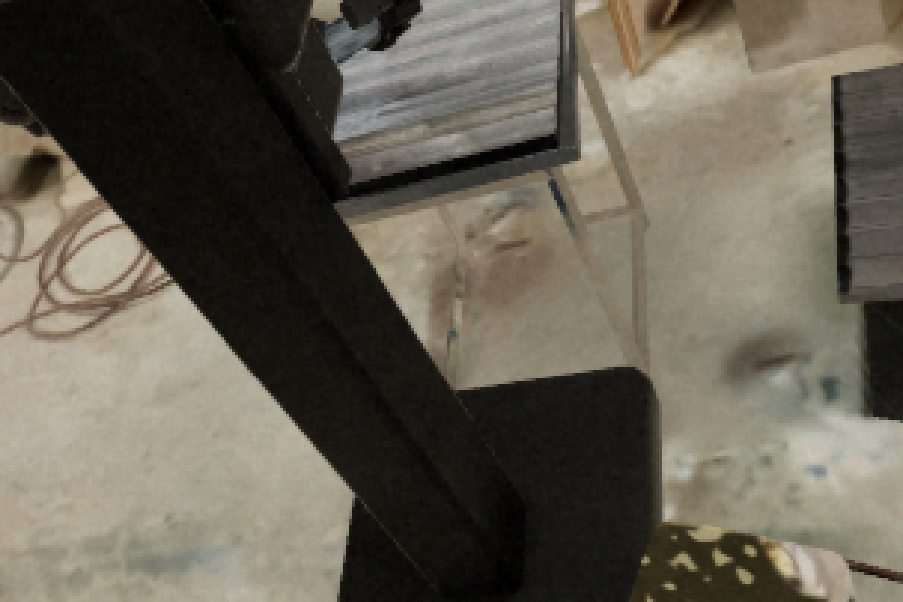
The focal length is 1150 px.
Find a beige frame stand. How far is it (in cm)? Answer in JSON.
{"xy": [633, 353], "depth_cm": 219.2}
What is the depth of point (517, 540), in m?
1.93
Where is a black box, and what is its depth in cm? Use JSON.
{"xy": [892, 245], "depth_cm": 179.6}
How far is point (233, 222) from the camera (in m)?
1.26
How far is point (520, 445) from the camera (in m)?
2.09
